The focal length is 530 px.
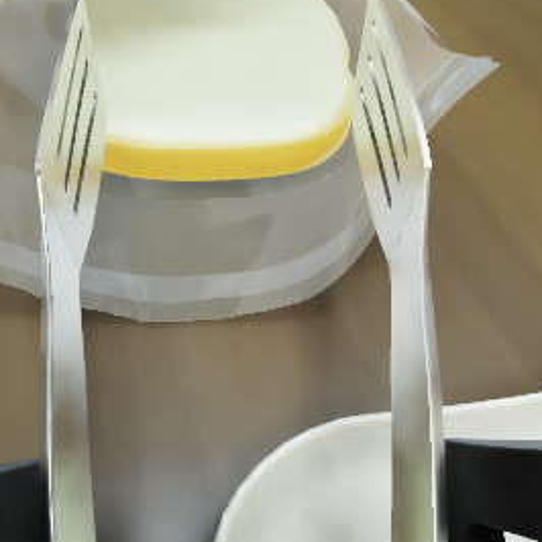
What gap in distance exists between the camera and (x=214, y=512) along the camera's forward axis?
4.27 inches

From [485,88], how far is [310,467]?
0.548 ft

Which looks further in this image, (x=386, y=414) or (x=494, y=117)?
(x=494, y=117)

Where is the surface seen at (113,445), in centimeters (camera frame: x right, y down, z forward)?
(-3.5, 4.1, 11.5)

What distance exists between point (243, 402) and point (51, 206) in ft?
0.213

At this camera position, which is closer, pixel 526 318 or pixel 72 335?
pixel 72 335

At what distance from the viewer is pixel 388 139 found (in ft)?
0.352

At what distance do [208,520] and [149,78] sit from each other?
0.436 feet

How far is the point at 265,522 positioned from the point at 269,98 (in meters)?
0.120

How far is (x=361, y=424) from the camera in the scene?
0.364 ft

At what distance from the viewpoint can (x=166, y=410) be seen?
12.1cm

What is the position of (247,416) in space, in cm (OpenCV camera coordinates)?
(-0.5, 3.4, 12.2)

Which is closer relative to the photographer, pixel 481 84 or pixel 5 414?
pixel 5 414

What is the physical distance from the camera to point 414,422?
0.079 metres

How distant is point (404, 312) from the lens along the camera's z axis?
3.58 inches

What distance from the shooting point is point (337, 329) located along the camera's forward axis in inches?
5.36

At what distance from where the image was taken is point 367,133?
12.3 cm
